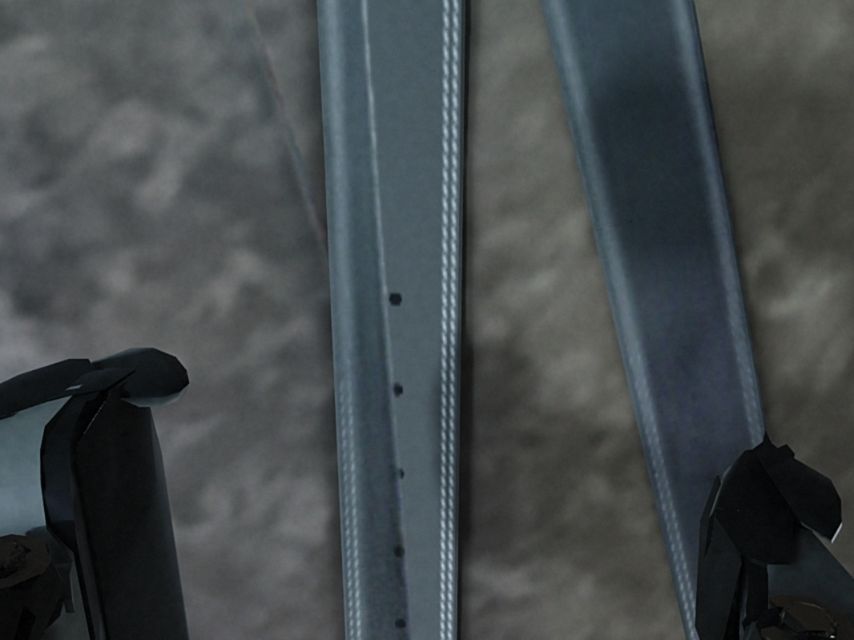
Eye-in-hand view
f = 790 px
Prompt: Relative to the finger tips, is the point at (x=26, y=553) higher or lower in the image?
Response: Lower

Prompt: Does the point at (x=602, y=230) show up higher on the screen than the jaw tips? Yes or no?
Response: Yes

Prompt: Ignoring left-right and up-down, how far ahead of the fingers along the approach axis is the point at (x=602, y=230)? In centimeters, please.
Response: Approximately 8.3 centimeters

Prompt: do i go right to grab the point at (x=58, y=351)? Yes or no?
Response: No

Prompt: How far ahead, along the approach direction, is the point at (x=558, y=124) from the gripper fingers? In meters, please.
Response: Approximately 0.086 meters

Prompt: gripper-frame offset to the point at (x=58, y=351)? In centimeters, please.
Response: Left 11.3 centimeters; down 1.3 centimeters; forward 8.9 centimeters

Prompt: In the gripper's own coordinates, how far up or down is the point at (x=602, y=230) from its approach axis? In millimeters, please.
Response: Up 23 millimeters

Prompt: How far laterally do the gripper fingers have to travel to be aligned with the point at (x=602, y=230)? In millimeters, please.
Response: Right 34 millimeters

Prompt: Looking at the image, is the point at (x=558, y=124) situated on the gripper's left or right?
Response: Right

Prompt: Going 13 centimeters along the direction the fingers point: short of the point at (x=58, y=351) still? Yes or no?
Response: No

